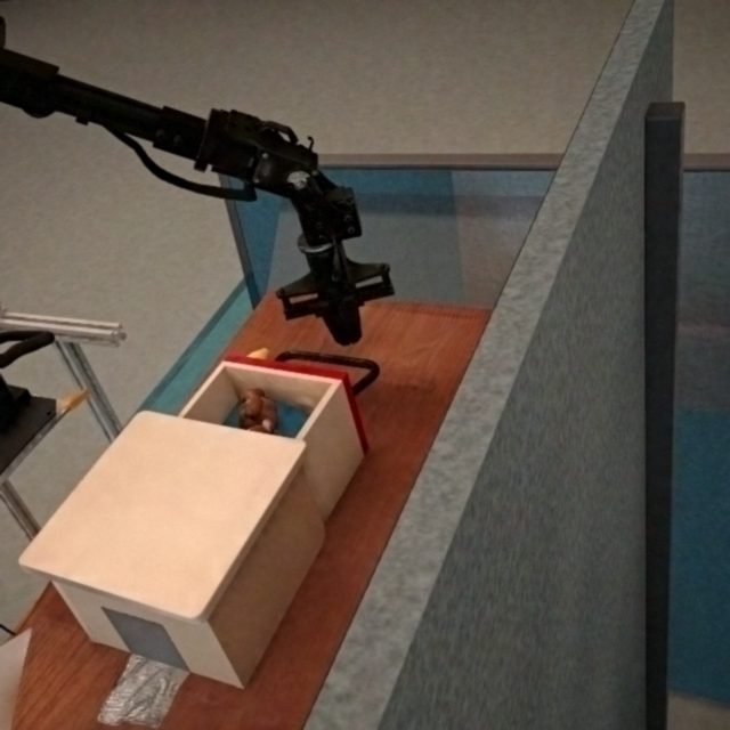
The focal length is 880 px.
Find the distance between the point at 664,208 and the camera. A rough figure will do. 23 inches
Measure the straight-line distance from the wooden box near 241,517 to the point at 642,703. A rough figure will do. 24 inches
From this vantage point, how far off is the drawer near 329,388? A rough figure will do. 27 inches
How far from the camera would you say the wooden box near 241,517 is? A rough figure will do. 22 inches
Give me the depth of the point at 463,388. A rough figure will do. 13 inches
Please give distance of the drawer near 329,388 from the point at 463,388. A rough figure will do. 14 inches
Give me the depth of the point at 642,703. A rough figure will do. 37 inches
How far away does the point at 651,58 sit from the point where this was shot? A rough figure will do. 22 inches
